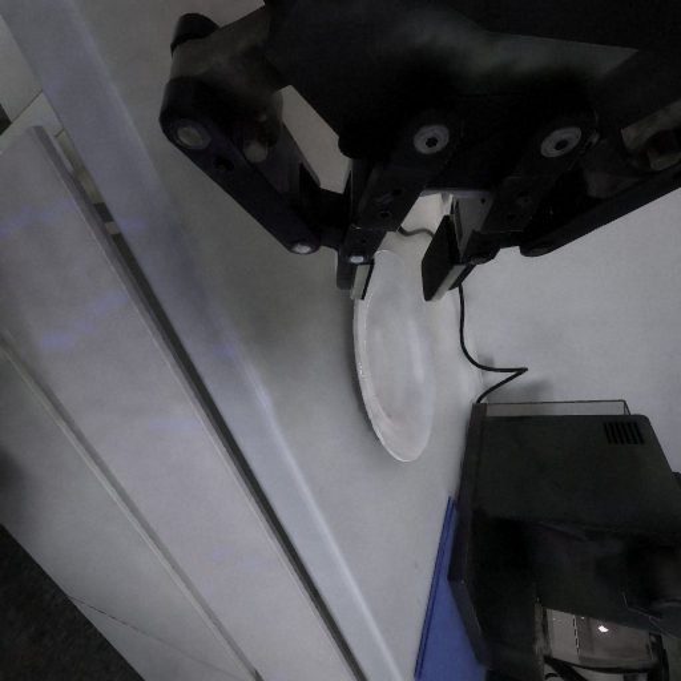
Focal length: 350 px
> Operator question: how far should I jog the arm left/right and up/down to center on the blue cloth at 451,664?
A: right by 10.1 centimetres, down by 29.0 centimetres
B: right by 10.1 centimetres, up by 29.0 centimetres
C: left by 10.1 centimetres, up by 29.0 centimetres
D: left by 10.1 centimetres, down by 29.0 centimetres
A
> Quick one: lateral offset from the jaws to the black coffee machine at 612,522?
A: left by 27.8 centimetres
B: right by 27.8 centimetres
B
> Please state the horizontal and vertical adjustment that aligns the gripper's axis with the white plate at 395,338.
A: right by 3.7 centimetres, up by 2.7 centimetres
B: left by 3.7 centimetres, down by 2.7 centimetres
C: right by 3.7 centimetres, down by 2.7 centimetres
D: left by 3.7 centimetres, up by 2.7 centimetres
A
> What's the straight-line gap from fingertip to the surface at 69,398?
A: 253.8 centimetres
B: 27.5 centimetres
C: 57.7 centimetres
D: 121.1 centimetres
B
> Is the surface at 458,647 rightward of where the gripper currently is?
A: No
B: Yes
B
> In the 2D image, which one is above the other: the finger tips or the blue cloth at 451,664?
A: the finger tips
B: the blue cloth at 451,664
A
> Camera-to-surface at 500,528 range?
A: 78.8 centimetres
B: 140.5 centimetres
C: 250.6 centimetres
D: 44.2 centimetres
D
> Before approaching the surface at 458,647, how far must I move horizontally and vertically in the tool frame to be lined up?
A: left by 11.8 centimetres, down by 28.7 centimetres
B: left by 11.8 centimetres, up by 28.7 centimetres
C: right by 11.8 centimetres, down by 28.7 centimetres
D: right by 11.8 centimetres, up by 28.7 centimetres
C
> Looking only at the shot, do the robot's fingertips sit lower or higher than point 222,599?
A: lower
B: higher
B
